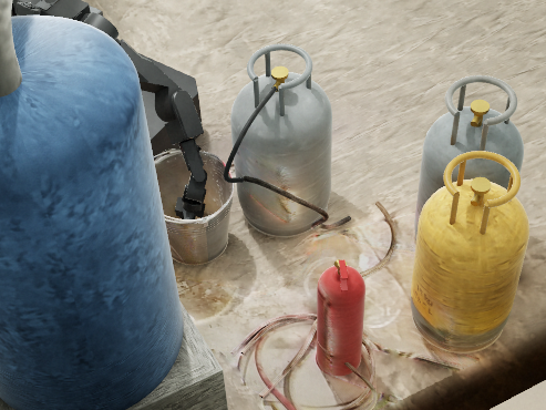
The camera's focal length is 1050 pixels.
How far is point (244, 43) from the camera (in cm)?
450.9
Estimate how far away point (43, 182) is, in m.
2.213
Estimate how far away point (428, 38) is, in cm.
439.1
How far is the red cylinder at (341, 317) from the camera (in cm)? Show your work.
Actual span ≈ 14.2 cm
Opposite edges: (317, 317), (364, 317)
Apparent span = 364 - 317 = 47 px
Depth = focal length * actual span / apparent span = 1050 * 14.2 / 47 = 317.2 cm
